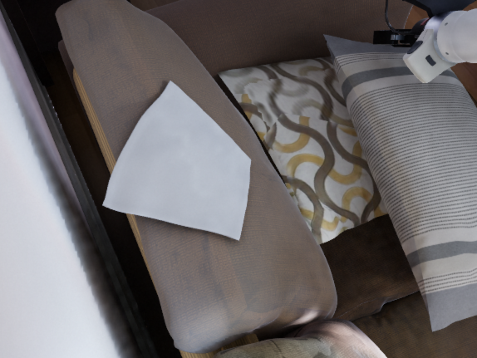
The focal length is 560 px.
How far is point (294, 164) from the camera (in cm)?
113.9
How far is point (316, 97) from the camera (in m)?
1.246
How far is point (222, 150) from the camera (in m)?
0.956
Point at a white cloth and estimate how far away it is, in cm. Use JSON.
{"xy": [187, 155], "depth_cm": 89.8}
